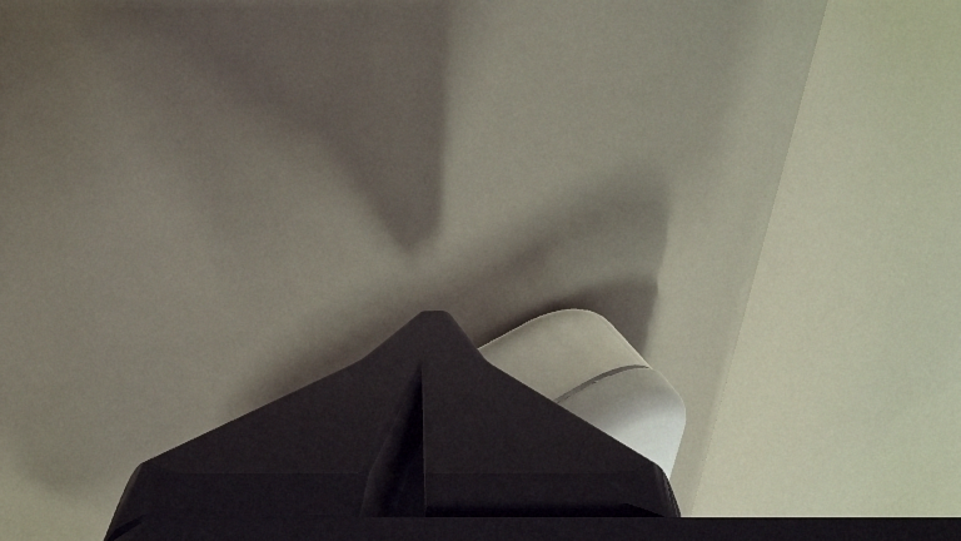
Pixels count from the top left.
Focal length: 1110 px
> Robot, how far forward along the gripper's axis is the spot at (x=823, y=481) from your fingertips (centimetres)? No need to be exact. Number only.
19
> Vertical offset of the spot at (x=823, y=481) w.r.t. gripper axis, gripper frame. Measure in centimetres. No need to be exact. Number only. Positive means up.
-18
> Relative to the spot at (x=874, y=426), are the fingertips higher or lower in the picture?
higher
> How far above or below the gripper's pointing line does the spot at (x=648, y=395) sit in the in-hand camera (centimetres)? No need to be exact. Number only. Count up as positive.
-2
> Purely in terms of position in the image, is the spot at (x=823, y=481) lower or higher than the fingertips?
lower
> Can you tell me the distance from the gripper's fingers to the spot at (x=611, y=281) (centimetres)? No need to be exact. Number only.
5
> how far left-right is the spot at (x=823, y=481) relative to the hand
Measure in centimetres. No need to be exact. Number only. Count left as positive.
-14
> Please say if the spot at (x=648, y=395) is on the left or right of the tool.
right
